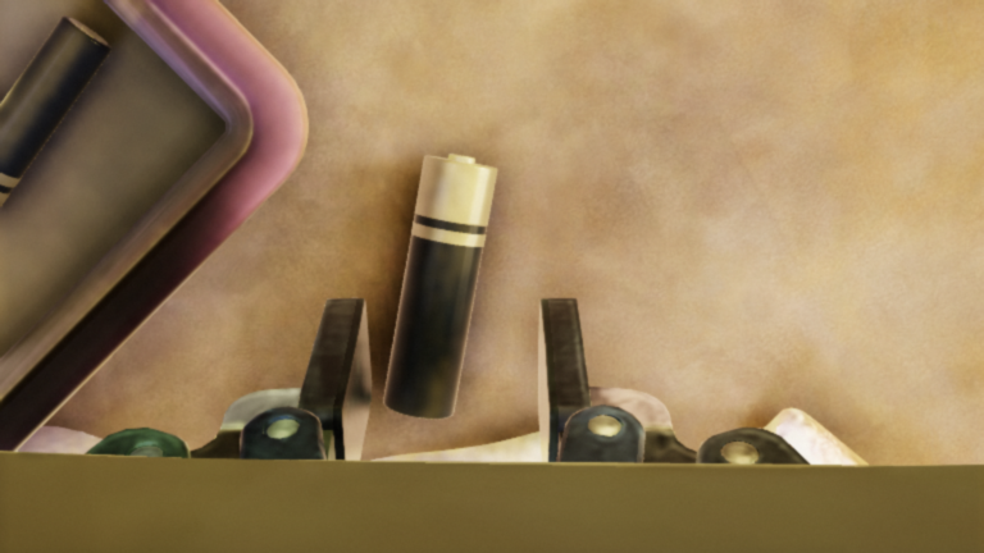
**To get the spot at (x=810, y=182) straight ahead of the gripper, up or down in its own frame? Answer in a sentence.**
In the gripper's own frame, pointing straight at the spot at (x=810, y=182) requires the gripper to move up.

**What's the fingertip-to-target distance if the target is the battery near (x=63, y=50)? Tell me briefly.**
Distance from the fingertips to the battery near (x=63, y=50): 87 mm.

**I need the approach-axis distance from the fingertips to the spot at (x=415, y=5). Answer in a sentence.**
Ignoring sideways offset, the spot at (x=415, y=5) is ahead of the fingertips along the approach axis by 40 mm.

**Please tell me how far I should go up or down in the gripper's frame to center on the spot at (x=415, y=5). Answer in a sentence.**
In the gripper frame, the vertical correction needed to align with the spot at (x=415, y=5) is 52 mm up.

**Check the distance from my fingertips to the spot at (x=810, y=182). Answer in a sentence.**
The separation between the fingertips and the spot at (x=810, y=182) measures 78 mm.

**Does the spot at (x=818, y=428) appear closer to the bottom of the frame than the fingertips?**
Yes.

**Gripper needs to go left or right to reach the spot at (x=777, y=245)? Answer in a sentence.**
With respect to the fingers, the spot at (x=777, y=245) is located on the right.

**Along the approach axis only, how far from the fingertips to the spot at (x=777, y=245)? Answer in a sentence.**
The remaining forward travel before the fingers are even with the spot at (x=777, y=245) is 23 mm.

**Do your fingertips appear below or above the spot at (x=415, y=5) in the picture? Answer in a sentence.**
In the picture, the fingertips are below the spot at (x=415, y=5).

